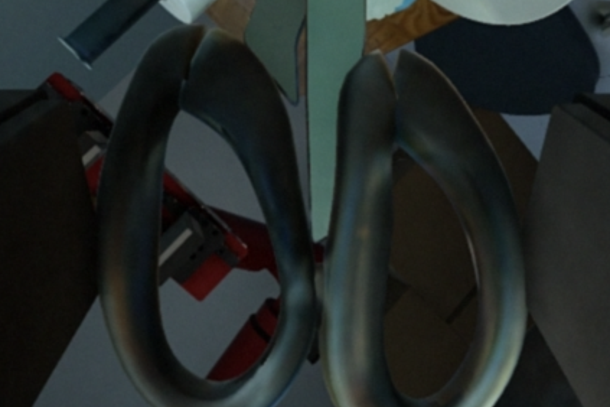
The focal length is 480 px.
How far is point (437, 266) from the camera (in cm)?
196.0
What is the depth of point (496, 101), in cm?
176.6
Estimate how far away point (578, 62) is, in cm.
134.9
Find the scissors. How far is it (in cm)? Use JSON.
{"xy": [193, 58], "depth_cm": 6.7}
